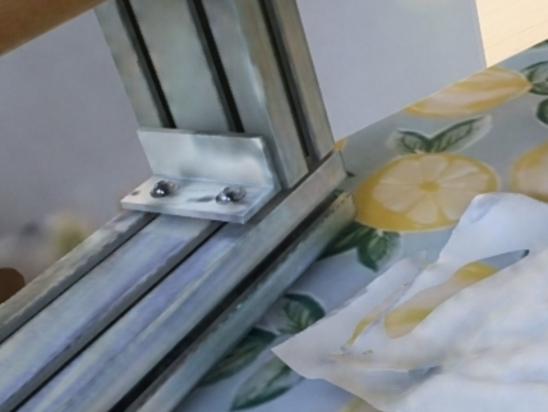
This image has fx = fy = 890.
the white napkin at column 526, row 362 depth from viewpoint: 28.3 cm
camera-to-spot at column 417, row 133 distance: 50.6 cm
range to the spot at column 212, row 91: 39.1 cm
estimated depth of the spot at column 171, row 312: 34.4 cm
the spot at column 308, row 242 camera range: 40.8 cm
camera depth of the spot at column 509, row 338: 30.8 cm
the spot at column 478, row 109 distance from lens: 51.1 cm
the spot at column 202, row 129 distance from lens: 40.8 cm
